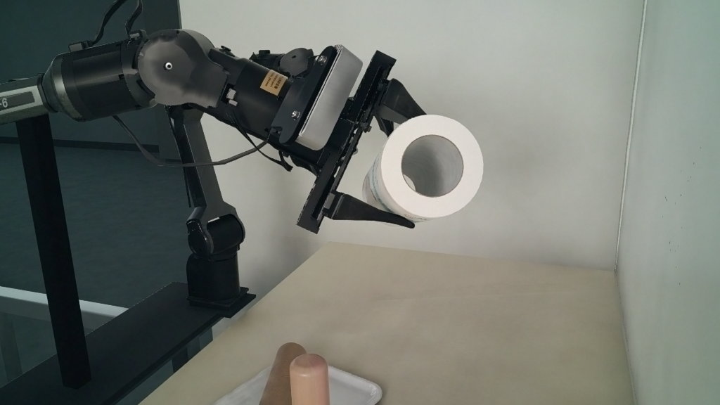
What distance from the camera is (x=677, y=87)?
0.749 meters

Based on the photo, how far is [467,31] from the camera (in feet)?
4.263

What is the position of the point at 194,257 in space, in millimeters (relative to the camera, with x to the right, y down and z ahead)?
(-316, 105, 1119)

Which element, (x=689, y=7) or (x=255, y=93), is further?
(x=689, y=7)

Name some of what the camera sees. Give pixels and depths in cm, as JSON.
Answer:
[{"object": "wooden paper towel holder", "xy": [304, 390], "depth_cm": 38.0}, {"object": "white paper towel roll", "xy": [412, 146], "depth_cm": 49.1}]

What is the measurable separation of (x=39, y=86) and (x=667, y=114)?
75.9 cm

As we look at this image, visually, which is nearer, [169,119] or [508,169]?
[169,119]

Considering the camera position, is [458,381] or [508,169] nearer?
[458,381]

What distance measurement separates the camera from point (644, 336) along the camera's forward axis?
84.2 centimetres

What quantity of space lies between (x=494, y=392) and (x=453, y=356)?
0.377ft

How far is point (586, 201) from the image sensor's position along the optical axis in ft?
4.302

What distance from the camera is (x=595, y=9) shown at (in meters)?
1.202

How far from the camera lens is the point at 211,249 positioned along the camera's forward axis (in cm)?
106.5

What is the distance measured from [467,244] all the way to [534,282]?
8.11 inches

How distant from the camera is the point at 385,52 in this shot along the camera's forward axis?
137.5 centimetres

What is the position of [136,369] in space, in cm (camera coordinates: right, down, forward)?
(-35.1, 26.2, 91.9)

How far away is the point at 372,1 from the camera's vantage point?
1.353 meters

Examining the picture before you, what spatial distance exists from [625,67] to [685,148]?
61.4 cm
